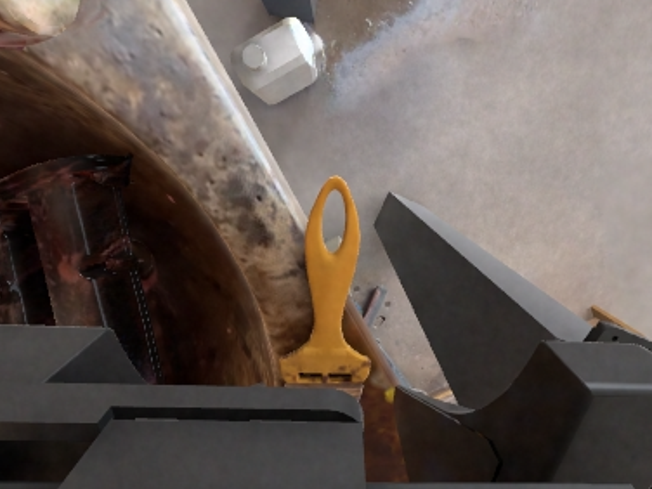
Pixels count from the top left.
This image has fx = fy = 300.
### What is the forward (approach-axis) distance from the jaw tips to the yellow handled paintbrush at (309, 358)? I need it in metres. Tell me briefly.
It's 0.082 m.

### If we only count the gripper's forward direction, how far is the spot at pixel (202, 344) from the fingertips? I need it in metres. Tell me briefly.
0.292 m from the fingertips.

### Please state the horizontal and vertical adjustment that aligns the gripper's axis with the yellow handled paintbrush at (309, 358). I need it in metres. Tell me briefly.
Move 0.023 m to the left and 0.059 m down.

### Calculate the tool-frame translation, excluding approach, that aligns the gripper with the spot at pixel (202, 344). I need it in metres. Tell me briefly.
Shift 0.233 m to the left and 0.228 m down.

